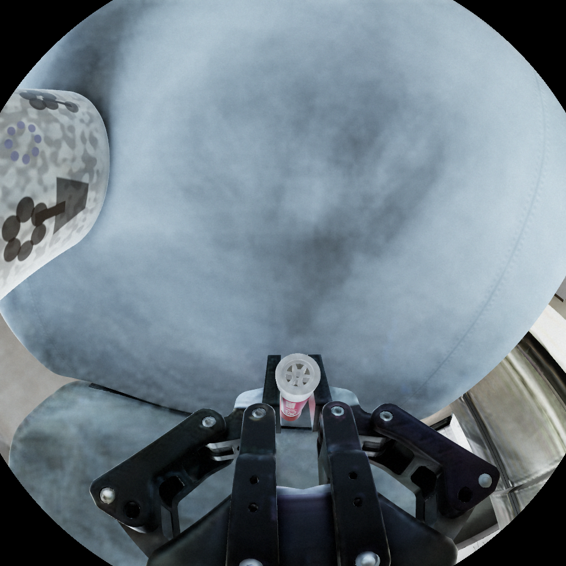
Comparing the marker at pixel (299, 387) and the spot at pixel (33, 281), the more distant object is the spot at pixel (33, 281).
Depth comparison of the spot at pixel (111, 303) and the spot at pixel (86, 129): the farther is the spot at pixel (111, 303).
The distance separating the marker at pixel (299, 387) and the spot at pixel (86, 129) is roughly 146mm.
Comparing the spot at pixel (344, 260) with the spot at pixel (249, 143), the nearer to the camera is the spot at pixel (249, 143).
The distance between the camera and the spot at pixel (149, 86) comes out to 66mm.
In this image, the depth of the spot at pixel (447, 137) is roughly 75mm.
